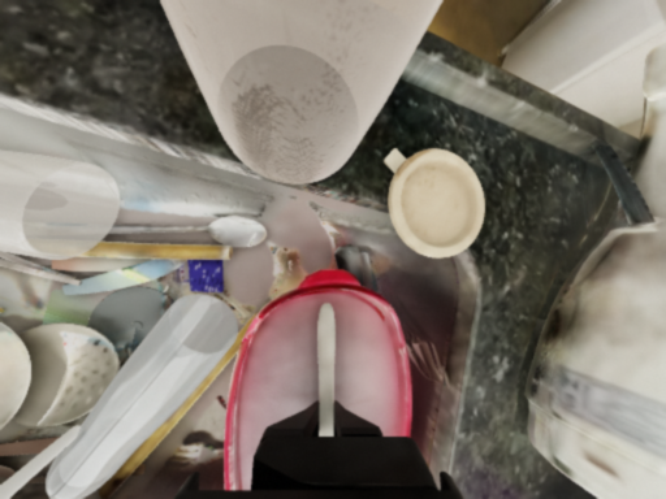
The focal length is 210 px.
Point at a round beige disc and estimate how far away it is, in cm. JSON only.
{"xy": [420, 189], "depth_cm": 15.1}
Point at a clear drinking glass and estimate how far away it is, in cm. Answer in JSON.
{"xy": [65, 215], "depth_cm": 20.1}
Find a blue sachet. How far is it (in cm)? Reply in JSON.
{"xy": [204, 269], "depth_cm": 22.7}
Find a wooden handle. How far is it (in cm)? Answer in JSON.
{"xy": [176, 250], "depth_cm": 21.1}
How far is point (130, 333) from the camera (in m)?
0.215
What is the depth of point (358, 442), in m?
0.091
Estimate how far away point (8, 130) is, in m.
0.156
